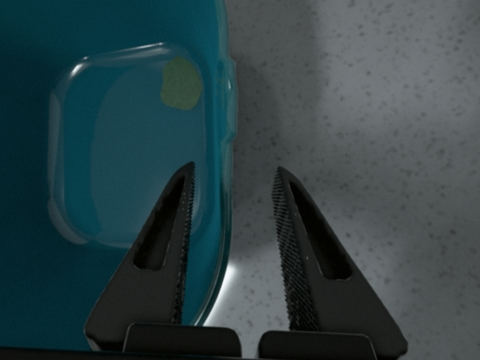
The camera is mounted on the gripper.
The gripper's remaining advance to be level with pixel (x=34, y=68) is 13.1 cm.
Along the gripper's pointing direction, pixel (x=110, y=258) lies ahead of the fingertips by 3.1 cm.
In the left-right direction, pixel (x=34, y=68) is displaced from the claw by 15.0 cm to the left.
